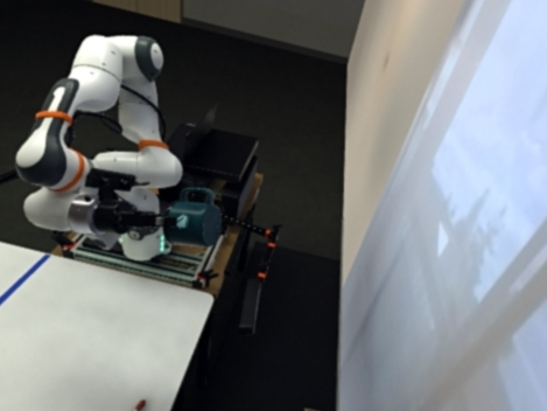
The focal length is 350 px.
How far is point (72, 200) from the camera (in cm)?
76.7
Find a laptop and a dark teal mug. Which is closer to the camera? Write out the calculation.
Laptop: pixel (215, 145), depth ≈ 156.9 cm
Dark teal mug: pixel (200, 216), depth ≈ 74.7 cm
Depths: 74.7 < 156.9
Answer: dark teal mug
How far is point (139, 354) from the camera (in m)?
1.037
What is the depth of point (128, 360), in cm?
101.8
